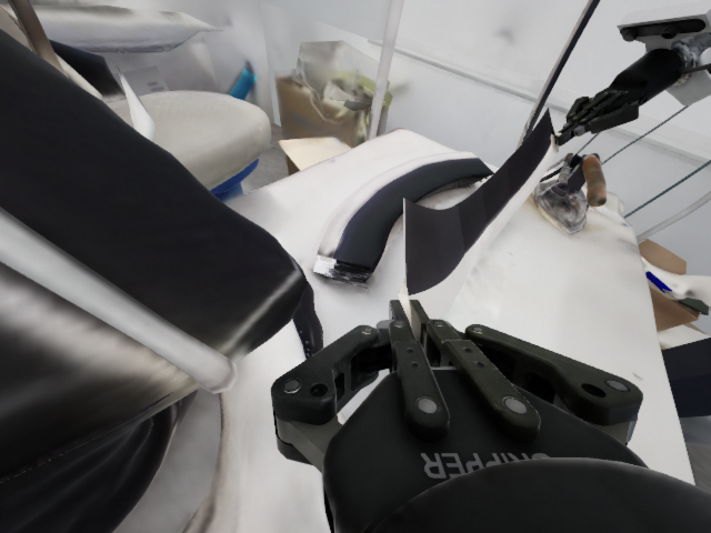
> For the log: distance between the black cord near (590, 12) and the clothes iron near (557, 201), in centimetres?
~38.1 cm.
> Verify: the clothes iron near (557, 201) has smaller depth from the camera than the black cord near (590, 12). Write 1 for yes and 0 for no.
0
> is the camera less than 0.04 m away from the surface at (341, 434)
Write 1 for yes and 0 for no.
0
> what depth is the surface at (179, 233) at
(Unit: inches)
~3.3 in.
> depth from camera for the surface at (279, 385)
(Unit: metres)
~0.079 m.
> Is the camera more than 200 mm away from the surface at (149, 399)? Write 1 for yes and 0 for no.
0
